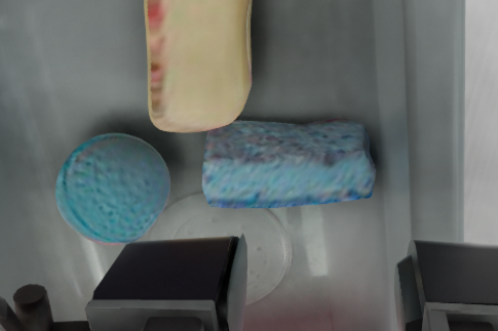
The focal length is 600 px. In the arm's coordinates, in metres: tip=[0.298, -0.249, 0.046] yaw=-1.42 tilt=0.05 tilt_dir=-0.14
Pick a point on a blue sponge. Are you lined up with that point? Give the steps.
Blue sponge: at (343, 171)
Spot straight below the gripper: (317, 113)
Error right in the image ≈ 0.010 m
Error up in the image ≈ -0.016 m
Image right, in the arm's axes = (cos(yaw), sin(yaw)) = (cos(-1.42), sin(-1.42)) = (0.150, -0.989)
Image up, in the arm's axes = (-sin(yaw), cos(yaw)) = (0.989, 0.150)
Move = error right × image right + error up × image up = 0.010 × (0.150, -0.989) + (-0.016) × (0.989, 0.150) = (-0.014, -0.012) m
New position = tip + move = (0.298, -0.249) + (-0.014, -0.012) = (0.284, -0.261) m
Length of the move = √((-0.014)² + (-0.012)²) = 0.018 m
Lined up (within 0.02 m)? 0.018 < 0.02, so yes
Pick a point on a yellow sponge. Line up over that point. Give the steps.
Yellow sponge: at (219, 77)
Spot straight below the gripper: (317, 113)
Error right in the image ≈ -0.033 m
Error up in the image ≈ 0.025 m
Image right, in the arm's axes = (cos(yaw), sin(yaw)) = (cos(-1.42), sin(-1.42)) = (0.150, -0.989)
Image up, in the arm's axes = (-sin(yaw), cos(yaw)) = (0.989, 0.150)
Move = error right × image right + error up × image up = -0.033 × (0.150, -0.989) + 0.025 × (0.989, 0.150) = (0.020, 0.036) m
New position = tip + move = (0.298, -0.249) + (0.020, 0.036) = (0.318, -0.213) m
Length of the move = √(0.020² + 0.036²) = 0.041 m
Lined up already (within 0.02 m)? 0.041 ≥ 0.02, so no
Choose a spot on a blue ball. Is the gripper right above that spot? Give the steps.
Blue ball: at (111, 210)
Spot straight below the gripper: (317, 113)
Error right in the image ≈ -0.071 m
Error up in the image ≈ -0.021 m
Image right, in the arm's axes = (cos(yaw), sin(yaw)) = (cos(-1.42), sin(-1.42)) = (0.150, -0.989)
Image up, in the arm's axes = (-sin(yaw), cos(yaw)) = (0.989, 0.150)
Move = error right × image right + error up × image up = -0.071 × (0.150, -0.989) + (-0.021) × (0.989, 0.150) = (-0.031, 0.067) m
New position = tip + move = (0.298, -0.249) + (-0.031, 0.067) = (0.267, -0.182) m
Length of the move = √((-0.031)² + 0.067²) = 0.074 m
Lined up (within 0.02 m)? 0.074 ≥ 0.02, so no
